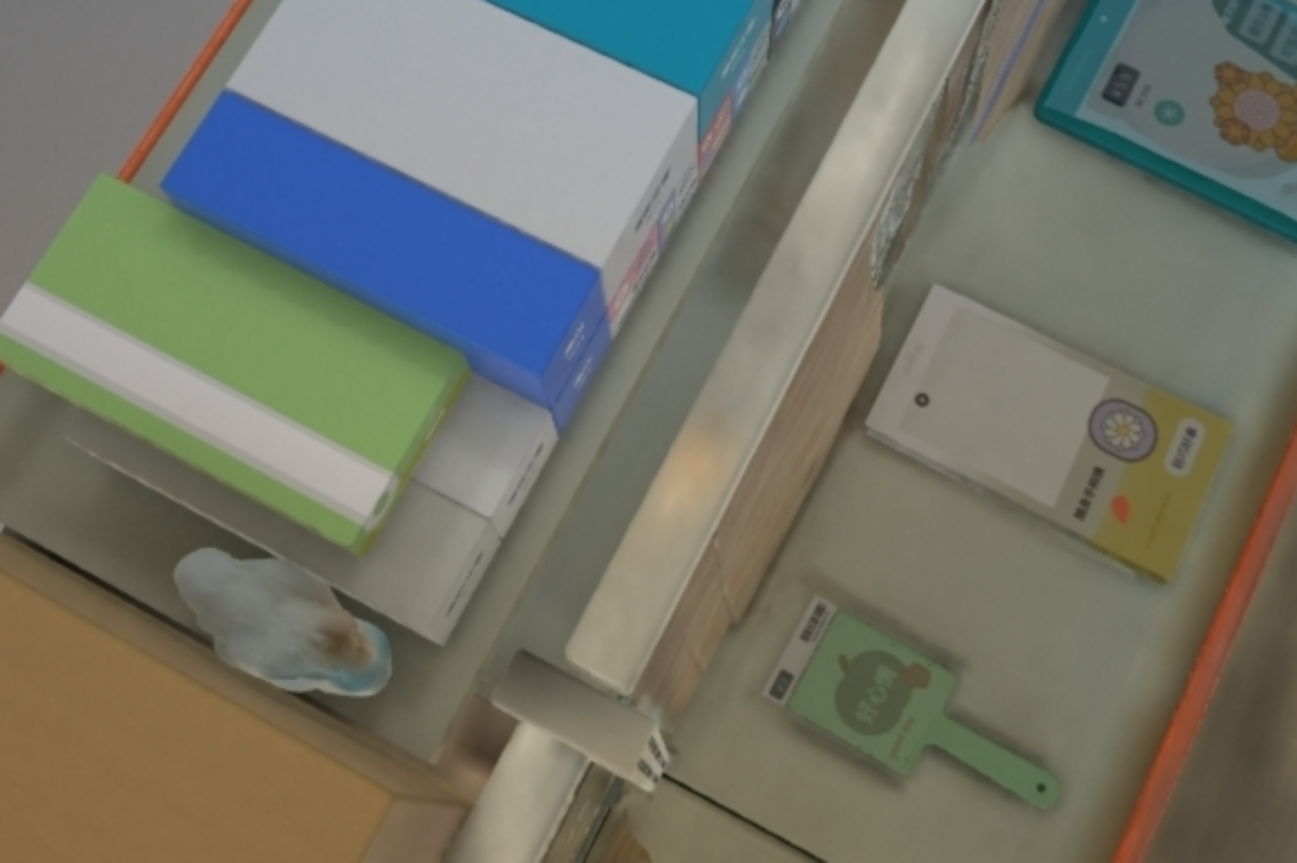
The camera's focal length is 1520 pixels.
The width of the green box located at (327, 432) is 95 mm.
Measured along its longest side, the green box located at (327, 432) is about 195 mm.
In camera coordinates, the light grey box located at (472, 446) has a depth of 668 mm.
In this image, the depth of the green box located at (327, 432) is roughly 644 mm.
